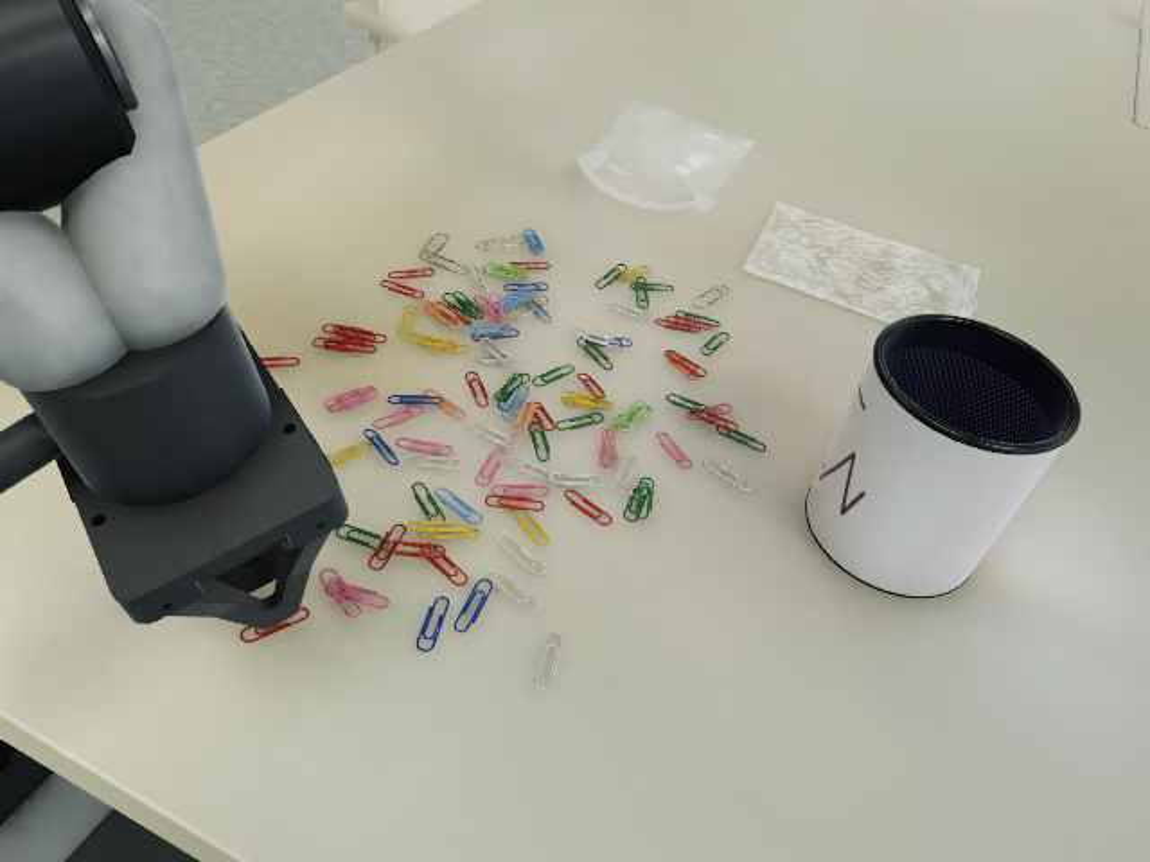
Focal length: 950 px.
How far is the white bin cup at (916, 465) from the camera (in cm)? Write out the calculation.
Real size ≈ 12.7 cm
Endpoints: (841, 568), (1013, 335)
Size in pixels = √((1013 - 841)² + (568 - 335)²) = 290 px
Distance = focal length · real size / size in pixels = 950 · 12.7 / 290 = 41.6 cm
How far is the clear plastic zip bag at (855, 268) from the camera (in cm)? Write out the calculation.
Real size ≈ 14.5 cm
Endpoints: (758, 237), (975, 308)
Size in pixels = √((975 - 758)² + (308 - 237)²) = 228 px
Distance = focal length · real size / size in pixels = 950 · 14.5 / 228 = 60.4 cm
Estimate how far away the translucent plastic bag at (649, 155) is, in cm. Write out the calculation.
Real size ≈ 9.1 cm
Endpoints: (603, 138), (722, 183)
Size in pixels = √((722 - 603)² + (183 - 138)²) = 127 px
Distance = focal length · real size / size in pixels = 950 · 9.1 / 127 = 68.1 cm
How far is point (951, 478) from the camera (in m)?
0.373
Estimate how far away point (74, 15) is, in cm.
20.8
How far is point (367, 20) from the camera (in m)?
1.570
